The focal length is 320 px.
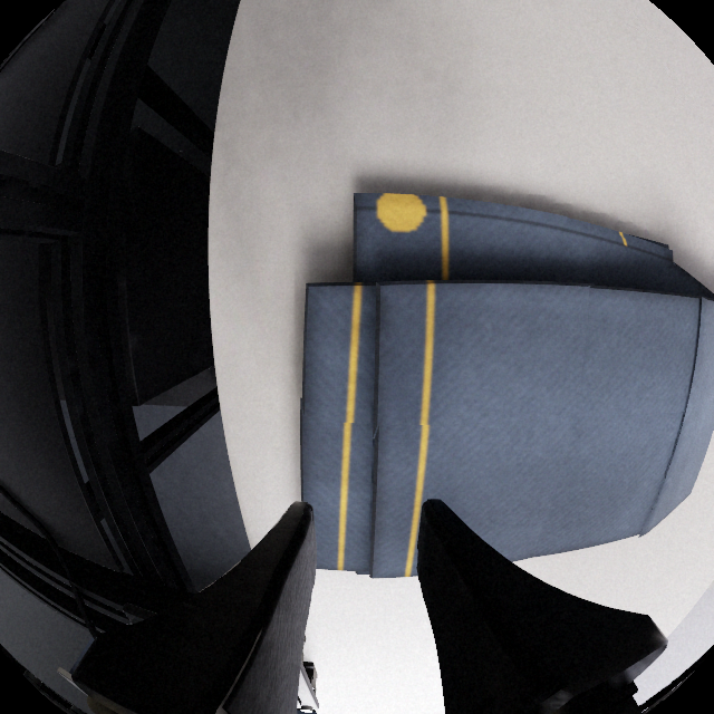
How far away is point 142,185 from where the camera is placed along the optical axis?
0.322 metres

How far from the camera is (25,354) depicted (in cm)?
11.4

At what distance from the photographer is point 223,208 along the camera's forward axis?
0.103m

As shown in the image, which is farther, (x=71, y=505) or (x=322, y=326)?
(x=71, y=505)

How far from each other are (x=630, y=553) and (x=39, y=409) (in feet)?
1.352

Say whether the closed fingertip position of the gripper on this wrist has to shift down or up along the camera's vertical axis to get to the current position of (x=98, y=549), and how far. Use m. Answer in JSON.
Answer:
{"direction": "down", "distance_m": 0.084}

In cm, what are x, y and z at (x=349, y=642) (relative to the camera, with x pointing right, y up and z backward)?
(-0.5, -18.7, -14.9)

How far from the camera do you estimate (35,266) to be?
10.4 centimetres

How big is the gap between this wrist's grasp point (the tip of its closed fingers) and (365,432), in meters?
0.032

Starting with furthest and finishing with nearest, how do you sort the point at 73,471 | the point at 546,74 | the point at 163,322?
the point at 163,322 > the point at 73,471 > the point at 546,74

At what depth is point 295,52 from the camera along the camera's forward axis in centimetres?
8.9

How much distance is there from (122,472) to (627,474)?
260 mm

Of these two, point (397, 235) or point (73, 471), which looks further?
point (73, 471)

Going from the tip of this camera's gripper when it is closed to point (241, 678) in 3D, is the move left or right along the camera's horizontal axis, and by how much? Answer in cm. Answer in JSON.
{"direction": "left", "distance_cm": 1.7}

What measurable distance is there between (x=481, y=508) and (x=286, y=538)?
80 millimetres

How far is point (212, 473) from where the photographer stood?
0.953m

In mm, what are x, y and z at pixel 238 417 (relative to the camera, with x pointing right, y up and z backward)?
(-47, -24, -118)

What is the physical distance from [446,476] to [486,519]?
0.099ft

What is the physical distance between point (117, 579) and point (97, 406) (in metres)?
0.139

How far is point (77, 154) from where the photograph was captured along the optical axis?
0.337 feet

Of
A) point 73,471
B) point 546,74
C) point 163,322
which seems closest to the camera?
point 546,74

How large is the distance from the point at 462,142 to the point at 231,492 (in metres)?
1.131

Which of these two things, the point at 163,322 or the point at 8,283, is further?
the point at 163,322

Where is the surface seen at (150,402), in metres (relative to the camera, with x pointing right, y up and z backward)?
(-0.494, -0.108, -0.644)

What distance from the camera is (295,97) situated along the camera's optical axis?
94mm

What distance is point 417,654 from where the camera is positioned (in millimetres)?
154

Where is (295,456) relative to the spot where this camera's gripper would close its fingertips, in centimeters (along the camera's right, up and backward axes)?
(-2.8, 1.0, -3.7)
